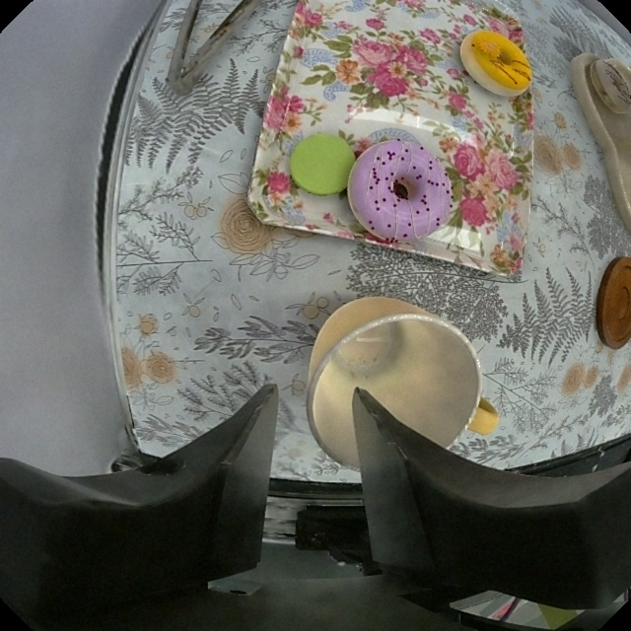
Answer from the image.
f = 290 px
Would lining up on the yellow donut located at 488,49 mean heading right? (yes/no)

yes

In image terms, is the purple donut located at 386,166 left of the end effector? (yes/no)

no

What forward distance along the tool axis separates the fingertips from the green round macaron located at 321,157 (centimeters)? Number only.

13.6

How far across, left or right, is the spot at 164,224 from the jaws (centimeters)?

11.7 to the left

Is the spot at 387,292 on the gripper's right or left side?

right

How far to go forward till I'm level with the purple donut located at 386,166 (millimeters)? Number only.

111

